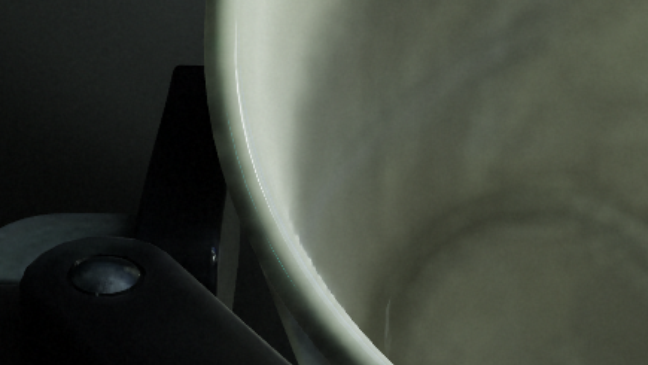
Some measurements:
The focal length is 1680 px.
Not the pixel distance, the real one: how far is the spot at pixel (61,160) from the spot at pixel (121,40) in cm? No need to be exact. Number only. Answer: 2
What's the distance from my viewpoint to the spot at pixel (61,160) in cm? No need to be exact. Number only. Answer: 24
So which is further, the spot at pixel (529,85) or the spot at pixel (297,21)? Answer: spot at pixel (529,85)
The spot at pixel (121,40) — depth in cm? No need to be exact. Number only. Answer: 24
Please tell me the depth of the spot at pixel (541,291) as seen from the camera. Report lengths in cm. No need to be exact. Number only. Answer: 24
